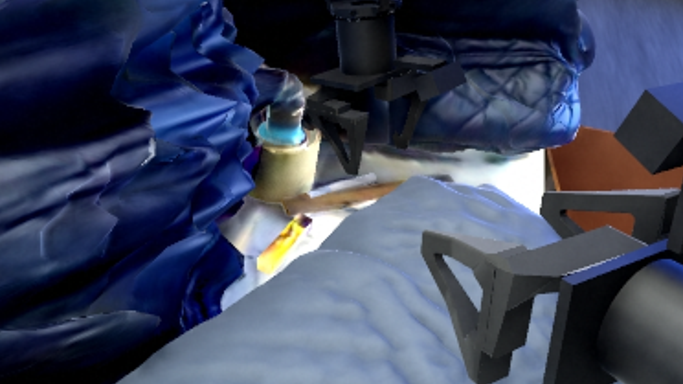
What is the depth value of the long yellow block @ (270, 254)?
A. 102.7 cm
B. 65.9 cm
B
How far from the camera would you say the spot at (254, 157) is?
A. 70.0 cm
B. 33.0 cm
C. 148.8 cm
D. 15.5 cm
A
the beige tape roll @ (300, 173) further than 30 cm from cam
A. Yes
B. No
A
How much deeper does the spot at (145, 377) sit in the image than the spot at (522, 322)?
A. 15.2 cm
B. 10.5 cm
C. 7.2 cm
A
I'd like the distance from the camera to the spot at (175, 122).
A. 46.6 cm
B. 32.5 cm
A
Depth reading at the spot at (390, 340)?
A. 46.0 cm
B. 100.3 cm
A
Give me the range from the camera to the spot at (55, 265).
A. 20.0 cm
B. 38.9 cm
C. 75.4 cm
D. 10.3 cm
B
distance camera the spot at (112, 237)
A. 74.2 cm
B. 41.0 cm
B
